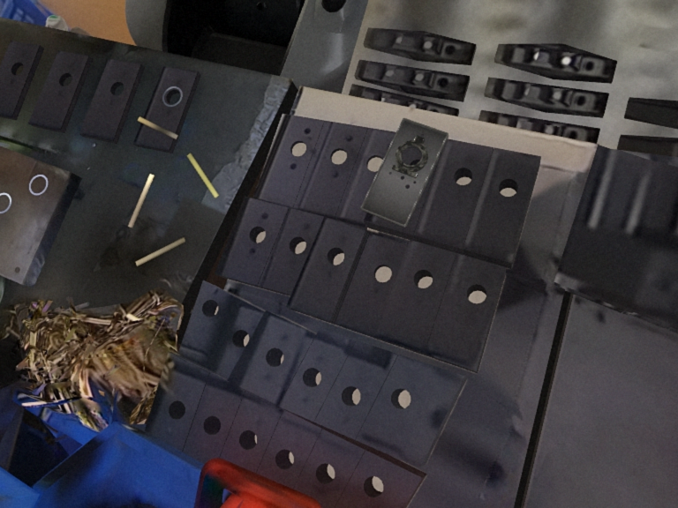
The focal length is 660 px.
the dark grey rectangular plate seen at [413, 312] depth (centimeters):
64.3
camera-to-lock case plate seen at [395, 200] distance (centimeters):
67.9
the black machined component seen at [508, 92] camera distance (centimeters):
81.9
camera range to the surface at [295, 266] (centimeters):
69.8
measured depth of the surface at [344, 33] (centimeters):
122.5
